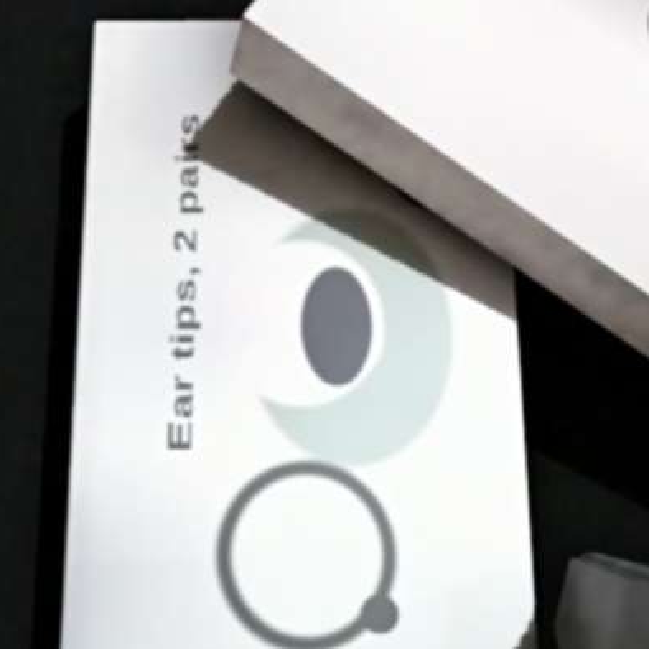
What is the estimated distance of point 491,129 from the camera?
0.401 ft

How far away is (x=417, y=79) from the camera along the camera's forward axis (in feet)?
0.399

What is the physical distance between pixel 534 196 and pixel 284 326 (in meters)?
0.030

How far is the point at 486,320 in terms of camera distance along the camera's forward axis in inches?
5.14

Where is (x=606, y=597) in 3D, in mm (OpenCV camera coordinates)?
(26, 25, 109)

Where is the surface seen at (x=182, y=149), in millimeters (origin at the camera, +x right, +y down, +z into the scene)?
(-17, -20, 135)

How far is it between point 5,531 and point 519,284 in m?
0.070

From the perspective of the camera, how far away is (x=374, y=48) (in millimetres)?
122

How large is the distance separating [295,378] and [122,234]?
0.085 ft

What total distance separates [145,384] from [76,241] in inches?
1.18

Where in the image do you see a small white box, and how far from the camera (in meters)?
(294,419), 0.126 meters

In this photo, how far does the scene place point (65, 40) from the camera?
6.16 inches

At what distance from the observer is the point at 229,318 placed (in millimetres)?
129

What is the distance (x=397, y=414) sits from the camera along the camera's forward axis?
0.127 meters

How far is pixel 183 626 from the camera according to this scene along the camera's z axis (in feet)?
0.392

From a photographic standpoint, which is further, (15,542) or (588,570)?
(15,542)
